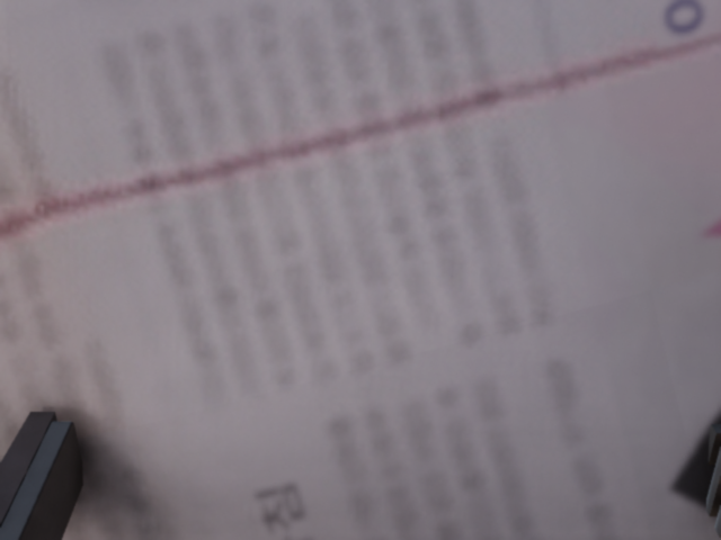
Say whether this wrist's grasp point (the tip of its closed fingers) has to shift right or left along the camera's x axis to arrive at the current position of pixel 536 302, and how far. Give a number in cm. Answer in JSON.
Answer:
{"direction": "right", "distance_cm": 2.0}

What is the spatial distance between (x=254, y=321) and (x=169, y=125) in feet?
0.10

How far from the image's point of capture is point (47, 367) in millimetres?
127

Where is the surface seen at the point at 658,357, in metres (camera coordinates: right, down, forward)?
(0.042, 0.012, 0.123)

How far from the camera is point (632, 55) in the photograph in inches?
4.59

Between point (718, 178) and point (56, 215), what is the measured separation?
0.09m

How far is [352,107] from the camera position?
119 mm

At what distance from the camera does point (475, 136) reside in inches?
4.66

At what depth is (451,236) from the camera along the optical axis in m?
0.12

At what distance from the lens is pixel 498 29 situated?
0.381ft

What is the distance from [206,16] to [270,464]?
64 mm

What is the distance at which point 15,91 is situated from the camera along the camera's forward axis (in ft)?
0.40

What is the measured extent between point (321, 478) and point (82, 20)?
7.2 centimetres

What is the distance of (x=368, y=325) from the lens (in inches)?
4.84

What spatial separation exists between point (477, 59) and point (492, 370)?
0.142ft

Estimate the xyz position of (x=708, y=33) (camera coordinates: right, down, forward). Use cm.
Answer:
(4.7, -3.2, 11.6)

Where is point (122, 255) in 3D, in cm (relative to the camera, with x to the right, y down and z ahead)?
(-3.4, -0.2, 12.4)

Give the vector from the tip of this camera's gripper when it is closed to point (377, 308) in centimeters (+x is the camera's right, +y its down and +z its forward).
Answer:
(-0.2, -2.1, -0.6)

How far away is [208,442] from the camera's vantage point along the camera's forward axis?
0.411 ft

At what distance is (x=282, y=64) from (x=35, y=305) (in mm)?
50

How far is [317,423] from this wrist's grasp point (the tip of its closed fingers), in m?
0.01
